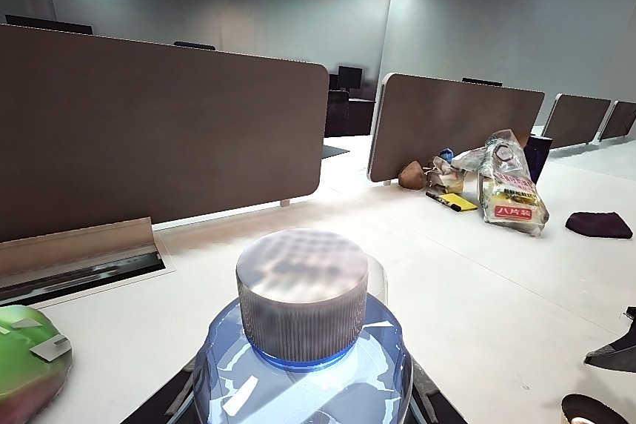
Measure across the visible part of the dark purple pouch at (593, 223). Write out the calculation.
Actual span ≈ 15.8 cm
Edge pixels: (565, 222), (627, 225)
Span in the image = √((627 - 565)² + (225 - 222)²) = 62 px
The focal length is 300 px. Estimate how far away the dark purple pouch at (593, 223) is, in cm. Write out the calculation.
Distance from the camera = focal length × actual span / span in the image = 300 × 15.8 / 62 = 76.5 cm
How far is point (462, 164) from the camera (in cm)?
88.2
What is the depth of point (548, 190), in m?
1.12
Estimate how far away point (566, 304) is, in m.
0.51
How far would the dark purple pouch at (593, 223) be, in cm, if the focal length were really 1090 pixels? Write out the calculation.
Distance from the camera = focal length × actual span / span in the image = 1090 × 15.8 / 62 = 277.8 cm
